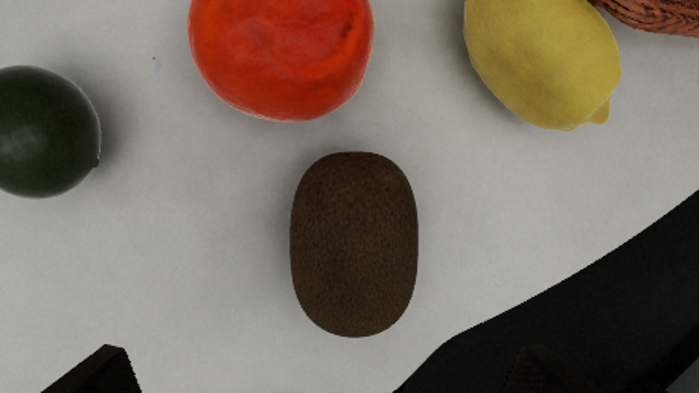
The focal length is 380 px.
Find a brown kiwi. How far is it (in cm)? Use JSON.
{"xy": [341, 207], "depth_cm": 12.9}
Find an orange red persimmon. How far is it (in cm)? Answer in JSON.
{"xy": [279, 34], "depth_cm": 11.2}
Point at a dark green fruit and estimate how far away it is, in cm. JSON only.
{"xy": [37, 134], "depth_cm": 11.0}
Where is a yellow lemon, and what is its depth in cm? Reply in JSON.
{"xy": [530, 55], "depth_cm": 12.5}
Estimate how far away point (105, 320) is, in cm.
17.8
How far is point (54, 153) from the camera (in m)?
0.117
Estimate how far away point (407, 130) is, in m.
0.178
